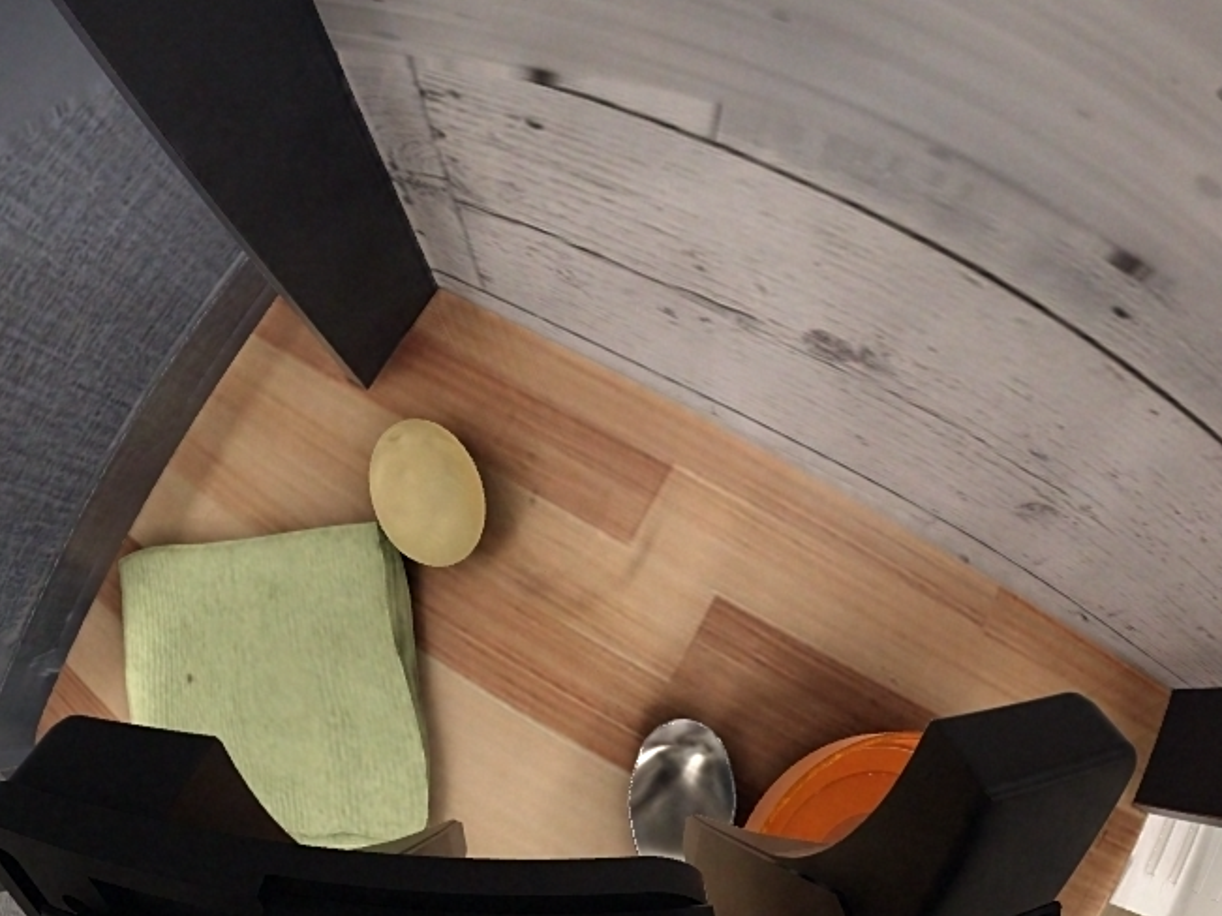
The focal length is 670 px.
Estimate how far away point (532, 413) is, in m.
0.22
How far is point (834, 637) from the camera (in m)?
0.19
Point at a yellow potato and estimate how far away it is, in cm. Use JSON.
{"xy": [419, 496], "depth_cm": 18.4}
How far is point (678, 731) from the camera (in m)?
0.18
